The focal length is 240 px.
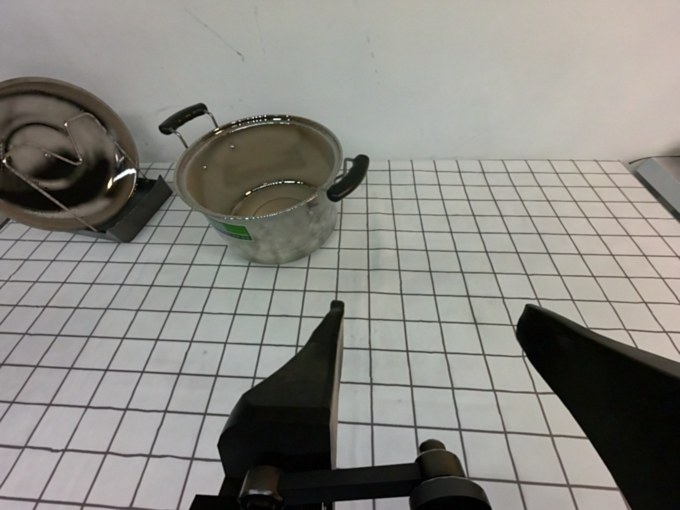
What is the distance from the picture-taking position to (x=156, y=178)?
509 millimetres

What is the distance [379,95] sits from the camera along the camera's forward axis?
0.417 m

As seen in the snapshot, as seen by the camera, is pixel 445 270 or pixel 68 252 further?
pixel 68 252

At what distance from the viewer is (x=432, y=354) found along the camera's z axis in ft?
0.994

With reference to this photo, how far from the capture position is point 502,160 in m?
0.508

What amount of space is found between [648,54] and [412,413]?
0.624 meters

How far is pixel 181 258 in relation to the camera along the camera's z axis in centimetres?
39.4

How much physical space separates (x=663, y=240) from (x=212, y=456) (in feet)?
2.328

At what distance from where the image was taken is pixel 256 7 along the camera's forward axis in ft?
1.081

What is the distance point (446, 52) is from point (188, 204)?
0.430 meters

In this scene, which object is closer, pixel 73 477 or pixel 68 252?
pixel 73 477

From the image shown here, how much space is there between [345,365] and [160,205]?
44.9cm

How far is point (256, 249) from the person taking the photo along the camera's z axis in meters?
0.336

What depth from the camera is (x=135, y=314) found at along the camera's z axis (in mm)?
343

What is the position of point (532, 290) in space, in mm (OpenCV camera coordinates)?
(277, 52, 347)

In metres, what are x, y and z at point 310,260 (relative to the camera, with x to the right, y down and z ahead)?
(-0.047, 0.009, 0.386)
